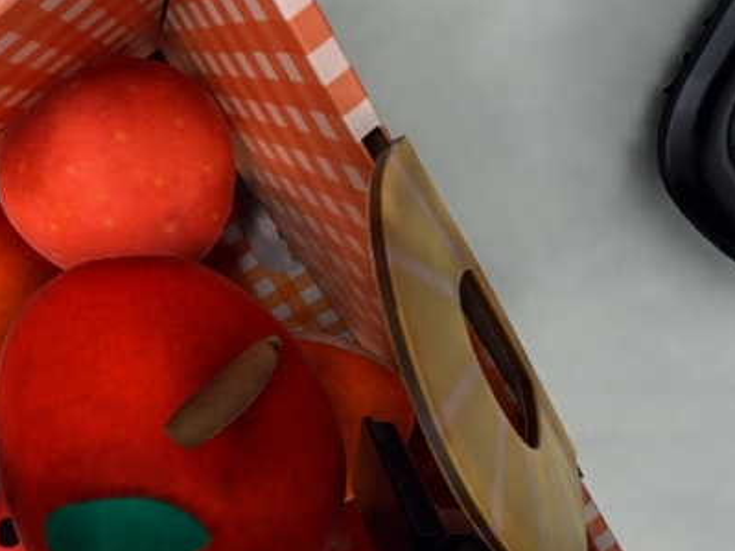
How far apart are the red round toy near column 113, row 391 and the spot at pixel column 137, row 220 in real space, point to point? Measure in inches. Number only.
1.5

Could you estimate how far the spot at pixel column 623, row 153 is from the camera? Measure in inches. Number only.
9.4

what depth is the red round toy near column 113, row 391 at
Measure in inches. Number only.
4.9

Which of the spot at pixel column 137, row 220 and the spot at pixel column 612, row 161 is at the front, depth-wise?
spot at pixel column 137, row 220

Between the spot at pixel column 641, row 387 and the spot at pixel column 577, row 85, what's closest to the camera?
spot at pixel column 577, row 85

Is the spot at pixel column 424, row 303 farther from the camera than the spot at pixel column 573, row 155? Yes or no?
No

